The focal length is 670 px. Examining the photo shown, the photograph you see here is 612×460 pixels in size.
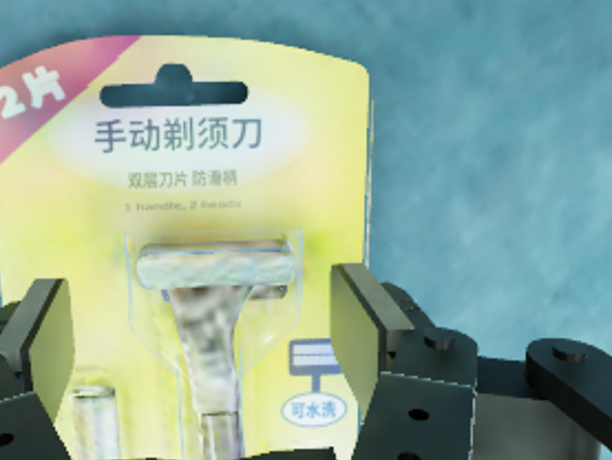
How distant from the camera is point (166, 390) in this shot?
180 millimetres

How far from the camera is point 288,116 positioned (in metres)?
0.162

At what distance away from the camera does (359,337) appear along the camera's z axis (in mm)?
134

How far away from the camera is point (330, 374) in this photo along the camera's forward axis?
0.609 ft

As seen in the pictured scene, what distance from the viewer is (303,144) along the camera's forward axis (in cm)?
16.5

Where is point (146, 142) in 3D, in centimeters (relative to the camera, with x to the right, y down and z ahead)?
(-4.0, -2.2, 15.8)

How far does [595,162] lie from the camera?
0.606ft

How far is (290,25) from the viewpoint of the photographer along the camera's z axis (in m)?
0.160

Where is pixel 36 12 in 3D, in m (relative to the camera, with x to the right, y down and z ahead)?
(-0.065, -0.052, 0.149)

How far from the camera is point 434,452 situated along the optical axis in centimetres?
7.8

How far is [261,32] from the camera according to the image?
159mm
